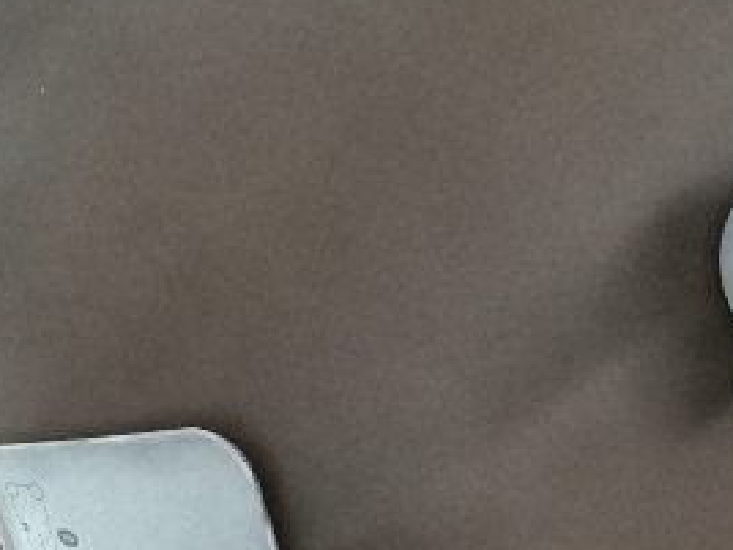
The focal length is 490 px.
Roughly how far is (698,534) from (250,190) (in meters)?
0.291

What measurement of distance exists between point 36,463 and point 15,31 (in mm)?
362

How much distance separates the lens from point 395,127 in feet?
0.750

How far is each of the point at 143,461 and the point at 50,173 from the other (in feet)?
0.677

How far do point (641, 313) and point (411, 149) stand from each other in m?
0.130

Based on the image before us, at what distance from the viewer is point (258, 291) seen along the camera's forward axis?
247 mm

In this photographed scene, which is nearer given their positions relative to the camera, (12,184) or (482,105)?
(482,105)

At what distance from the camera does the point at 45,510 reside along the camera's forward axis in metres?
0.301

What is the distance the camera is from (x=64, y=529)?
29.5 centimetres

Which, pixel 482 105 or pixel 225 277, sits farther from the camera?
pixel 225 277

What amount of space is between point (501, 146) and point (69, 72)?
306mm

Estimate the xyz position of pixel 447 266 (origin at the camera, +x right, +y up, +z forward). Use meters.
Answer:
(0.036, 0.004, 0.221)

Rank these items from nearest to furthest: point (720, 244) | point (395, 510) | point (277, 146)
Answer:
point (720, 244) → point (395, 510) → point (277, 146)

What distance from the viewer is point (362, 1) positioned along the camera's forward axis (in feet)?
0.771

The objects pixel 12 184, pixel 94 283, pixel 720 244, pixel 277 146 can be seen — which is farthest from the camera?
pixel 12 184

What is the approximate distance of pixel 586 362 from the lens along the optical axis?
0.662 feet

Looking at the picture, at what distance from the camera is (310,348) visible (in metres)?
0.239

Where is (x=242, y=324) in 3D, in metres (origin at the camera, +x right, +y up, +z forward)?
(-0.065, -0.025, 0.250)

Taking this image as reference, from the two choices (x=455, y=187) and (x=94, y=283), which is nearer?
(x=455, y=187)

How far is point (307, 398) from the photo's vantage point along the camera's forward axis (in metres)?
0.239

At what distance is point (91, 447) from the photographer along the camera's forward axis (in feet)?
0.907

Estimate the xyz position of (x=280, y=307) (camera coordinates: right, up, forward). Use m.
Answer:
(-0.043, -0.016, 0.244)

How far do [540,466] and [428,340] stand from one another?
80 mm
